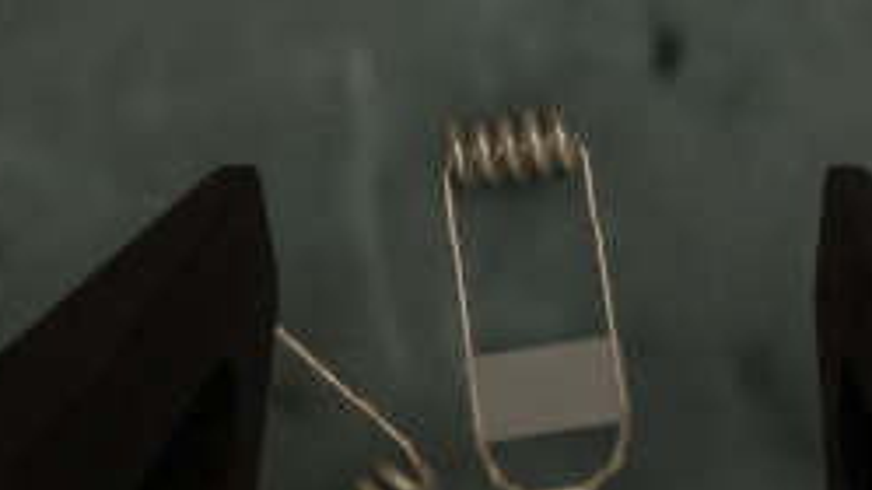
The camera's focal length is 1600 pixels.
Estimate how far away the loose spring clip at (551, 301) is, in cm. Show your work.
True size ≈ 1.6 cm
Edge pixels: (459, 315), (612, 293)
Apparent size = √((612 − 459)² + (315 − 293)²) = 155 px
Distance = focal length × true size / apparent size = 1600 × 1.6 / 155 = 16.5 cm
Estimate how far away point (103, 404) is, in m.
0.089
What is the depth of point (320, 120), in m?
0.171
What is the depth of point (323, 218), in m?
0.170
